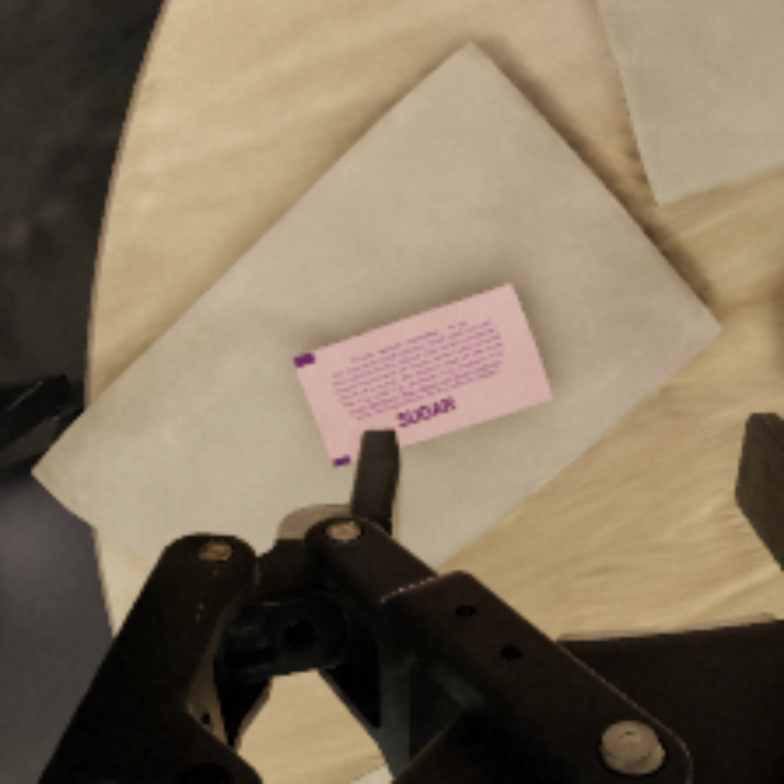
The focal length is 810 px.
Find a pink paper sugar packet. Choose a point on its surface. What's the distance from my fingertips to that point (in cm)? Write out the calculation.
Where the fingertips would meet: pixel (568, 445), depth: about 16.6 cm
Pink paper sugar packet: pixel (491, 362), depth: about 20.8 cm
Forward = object depth - fingertip depth = 20.8 - 16.6 = 4.2 cm
Right of the fingertips: about -1.1 cm
Down from the fingertips: about -1.4 cm
Distance = sqrt(forward^2 + right^2 + down^2) = sqrt(4.2^2 + (-1.1)^2 + (-1.4)^2) = 4.6 cm
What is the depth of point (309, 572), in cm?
11.3
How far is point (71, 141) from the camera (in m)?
0.915
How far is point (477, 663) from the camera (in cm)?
7.8
